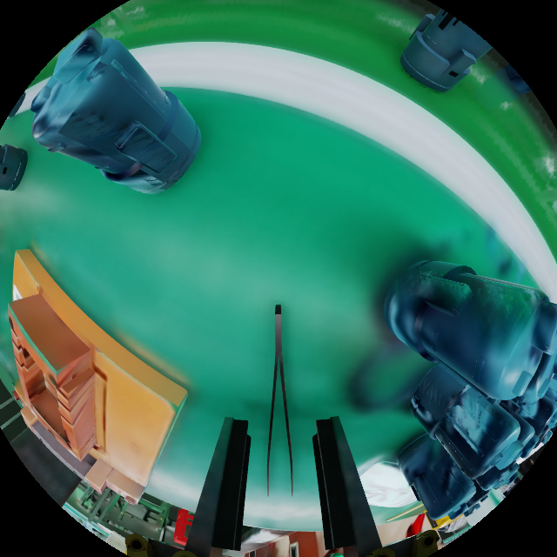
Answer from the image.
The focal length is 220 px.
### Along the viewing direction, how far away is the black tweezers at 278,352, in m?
about 0.096 m

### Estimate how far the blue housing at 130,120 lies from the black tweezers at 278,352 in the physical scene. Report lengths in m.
about 0.109 m

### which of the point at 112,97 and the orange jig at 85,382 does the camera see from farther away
the orange jig at 85,382

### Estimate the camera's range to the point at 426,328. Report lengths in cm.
about 6.6 cm

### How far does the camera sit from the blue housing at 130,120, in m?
about 0.044 m

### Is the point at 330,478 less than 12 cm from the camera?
yes

